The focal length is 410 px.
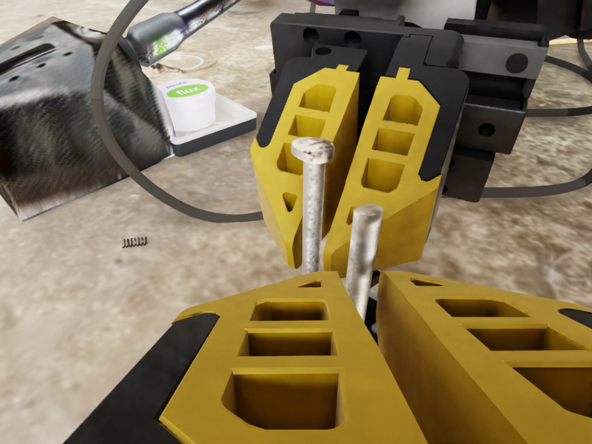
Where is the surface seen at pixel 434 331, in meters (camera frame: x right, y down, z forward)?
(0.017, 0.013, 0.050)

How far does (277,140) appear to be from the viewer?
130mm

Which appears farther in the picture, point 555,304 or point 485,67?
point 485,67

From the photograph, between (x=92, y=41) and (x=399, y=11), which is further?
(x=92, y=41)

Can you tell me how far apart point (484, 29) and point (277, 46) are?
7.5cm

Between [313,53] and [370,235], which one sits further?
[313,53]

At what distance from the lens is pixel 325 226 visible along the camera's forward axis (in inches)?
5.65

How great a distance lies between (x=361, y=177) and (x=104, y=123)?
125mm

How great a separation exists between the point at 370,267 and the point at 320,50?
9.7 centimetres

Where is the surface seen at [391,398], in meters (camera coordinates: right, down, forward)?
(0.008, 0.015, 0.035)

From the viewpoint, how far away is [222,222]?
0.218m

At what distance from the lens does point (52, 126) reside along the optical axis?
0.694ft

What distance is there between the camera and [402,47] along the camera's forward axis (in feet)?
0.437

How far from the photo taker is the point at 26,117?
0.201 m

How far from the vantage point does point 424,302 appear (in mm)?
62

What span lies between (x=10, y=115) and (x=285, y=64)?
0.472ft

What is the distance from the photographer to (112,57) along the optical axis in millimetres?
228
